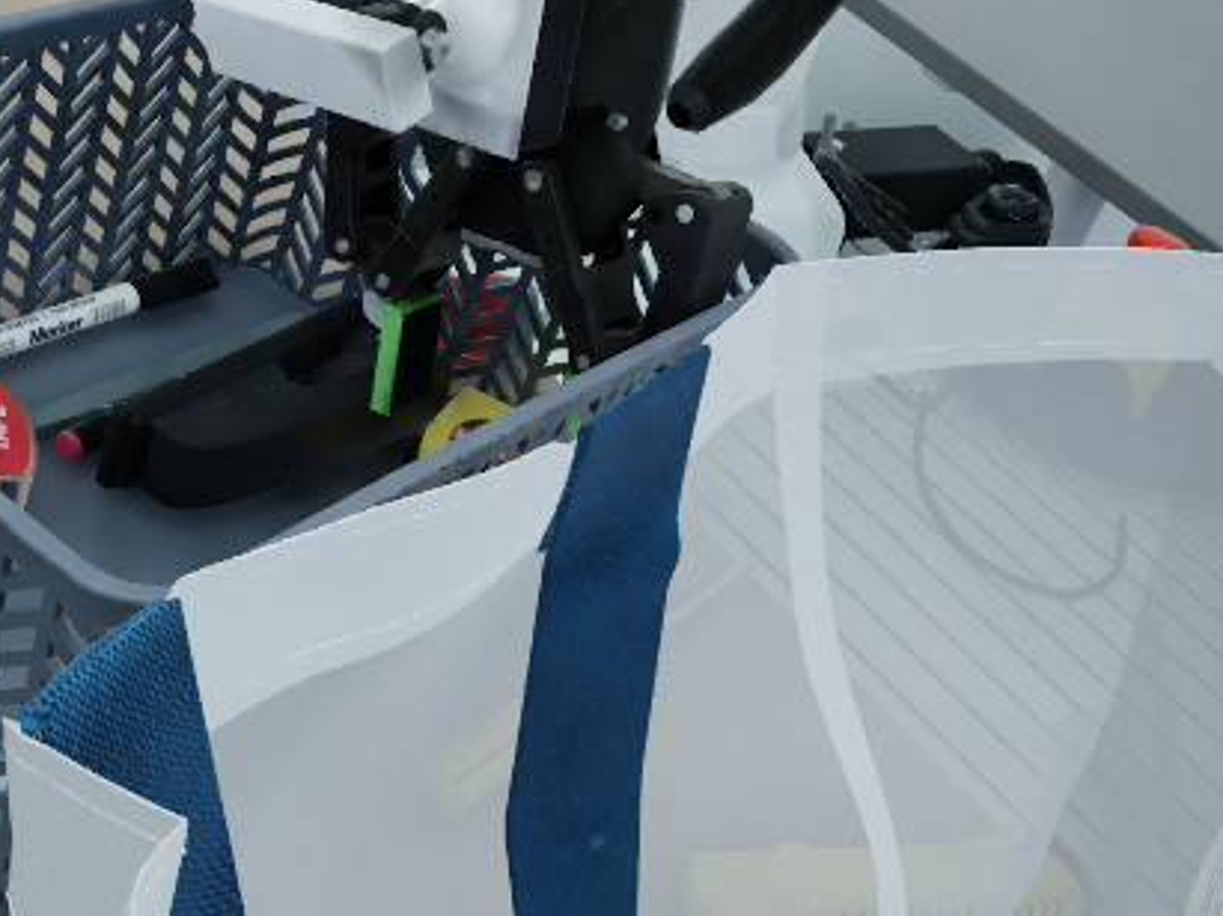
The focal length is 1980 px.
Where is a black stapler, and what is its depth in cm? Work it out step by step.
Position in the image: (215, 444)
Edge pixels: (240, 348), (302, 481)
Size in pixels = √((302 - 240)² + (481 - 348)²) = 147 px
Actual size ≈ 4.9 cm
Depth = focal length · actual size / size in pixels = 1980 · 4.9 / 147 = 66.0 cm
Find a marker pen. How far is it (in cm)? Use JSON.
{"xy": [28, 331], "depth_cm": 65.7}
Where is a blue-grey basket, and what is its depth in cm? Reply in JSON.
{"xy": [43, 560], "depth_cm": 40.9}
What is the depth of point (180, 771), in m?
0.271
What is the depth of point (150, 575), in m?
0.596
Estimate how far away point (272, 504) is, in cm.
64.2
